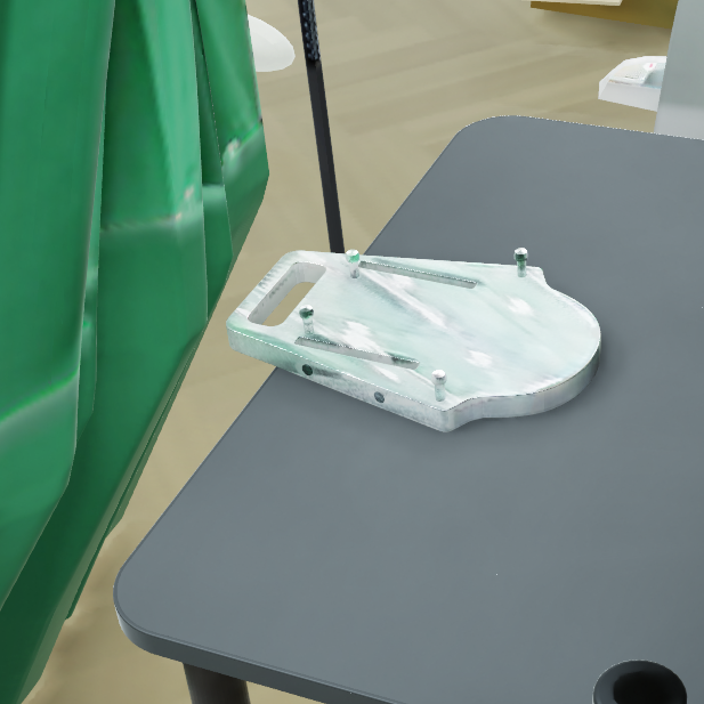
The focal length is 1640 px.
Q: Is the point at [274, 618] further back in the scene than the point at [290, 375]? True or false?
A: false
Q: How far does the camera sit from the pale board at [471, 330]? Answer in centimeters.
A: 122
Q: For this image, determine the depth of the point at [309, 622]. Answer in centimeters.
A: 103
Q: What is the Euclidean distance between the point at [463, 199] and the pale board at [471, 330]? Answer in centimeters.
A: 22
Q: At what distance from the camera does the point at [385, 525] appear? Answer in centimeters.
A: 109
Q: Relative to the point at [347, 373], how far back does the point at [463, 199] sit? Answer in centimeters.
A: 22
